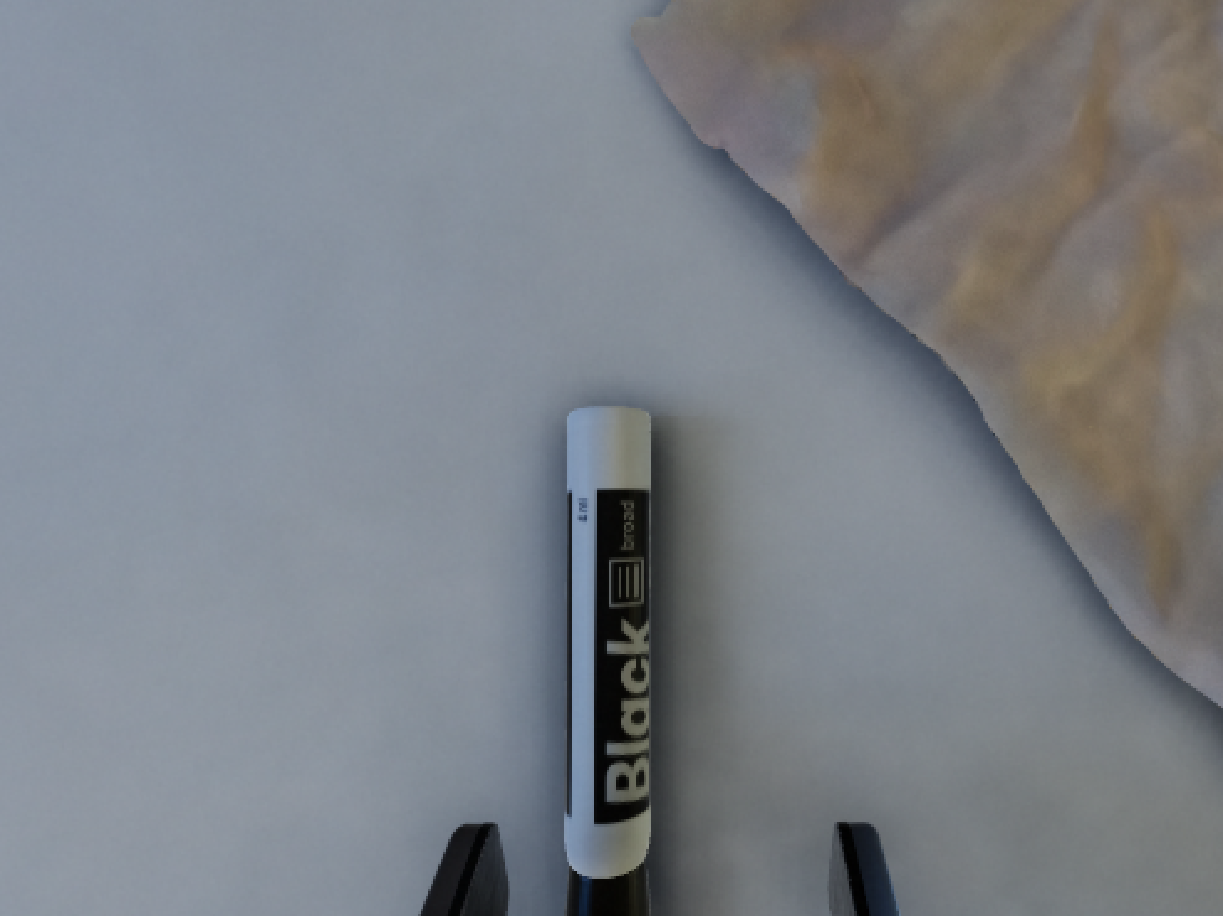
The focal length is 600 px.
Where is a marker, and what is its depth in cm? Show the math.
Position in the image: (617, 672)
Edges: (607, 406), (607, 878)
Apparent size = 878 - 406 = 472 px
True size ≈ 9.1 cm
Depth = focal length × true size / apparent size = 600 × 9.1 / 472 = 11.6 cm
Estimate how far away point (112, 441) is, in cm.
14.2
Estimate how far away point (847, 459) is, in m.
0.146
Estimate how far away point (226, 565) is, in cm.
13.8
